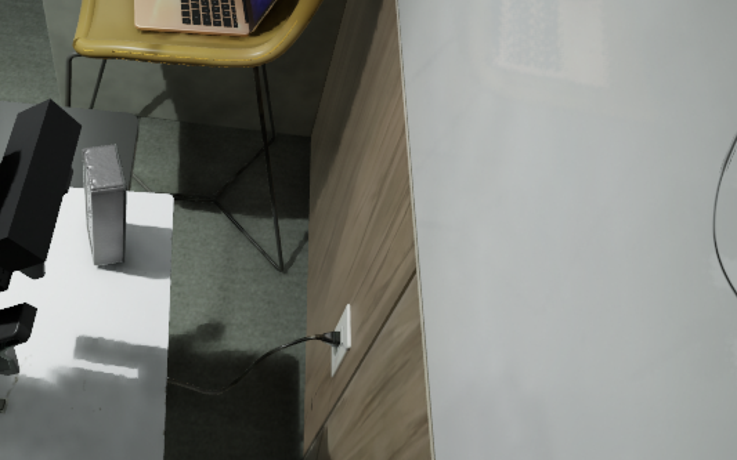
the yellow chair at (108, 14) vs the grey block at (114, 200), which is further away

yellow chair

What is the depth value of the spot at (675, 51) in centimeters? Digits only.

42.6

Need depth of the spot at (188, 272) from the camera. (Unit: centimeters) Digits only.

177.2

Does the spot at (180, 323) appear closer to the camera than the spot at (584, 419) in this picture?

No

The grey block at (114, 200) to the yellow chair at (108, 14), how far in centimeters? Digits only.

77.0

